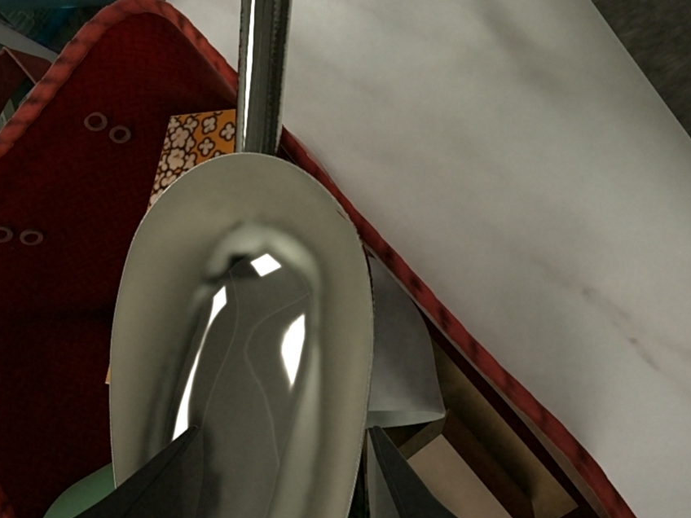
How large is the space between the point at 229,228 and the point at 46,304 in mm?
221

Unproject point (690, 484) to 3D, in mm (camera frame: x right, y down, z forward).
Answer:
(201, 132, 253)

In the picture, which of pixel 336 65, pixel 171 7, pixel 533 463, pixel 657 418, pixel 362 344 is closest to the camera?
pixel 362 344

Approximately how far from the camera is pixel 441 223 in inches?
12.07

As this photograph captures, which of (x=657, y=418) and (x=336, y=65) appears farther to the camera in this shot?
(x=336, y=65)

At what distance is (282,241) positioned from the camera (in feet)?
0.617

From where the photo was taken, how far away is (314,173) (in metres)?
0.155

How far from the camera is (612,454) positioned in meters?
0.266

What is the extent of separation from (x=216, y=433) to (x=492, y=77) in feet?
0.939

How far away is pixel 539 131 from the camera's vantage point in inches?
11.37

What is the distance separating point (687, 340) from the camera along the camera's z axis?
257mm

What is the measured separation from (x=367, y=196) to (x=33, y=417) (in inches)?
10.71

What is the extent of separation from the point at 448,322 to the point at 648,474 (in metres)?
0.222

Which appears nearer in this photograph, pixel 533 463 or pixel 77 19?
pixel 533 463

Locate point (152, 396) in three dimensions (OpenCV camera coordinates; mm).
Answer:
(-80, 57, 166)

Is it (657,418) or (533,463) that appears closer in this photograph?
(533,463)

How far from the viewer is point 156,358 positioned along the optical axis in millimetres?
169

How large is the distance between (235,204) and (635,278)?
0.807 feet

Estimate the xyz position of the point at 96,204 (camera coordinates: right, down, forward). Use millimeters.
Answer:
(-181, -39, 290)

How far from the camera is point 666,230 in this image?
10.44 inches

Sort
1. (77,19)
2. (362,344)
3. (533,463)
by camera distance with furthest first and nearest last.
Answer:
(77,19)
(533,463)
(362,344)

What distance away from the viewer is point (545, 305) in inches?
11.10

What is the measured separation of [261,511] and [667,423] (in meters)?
0.245
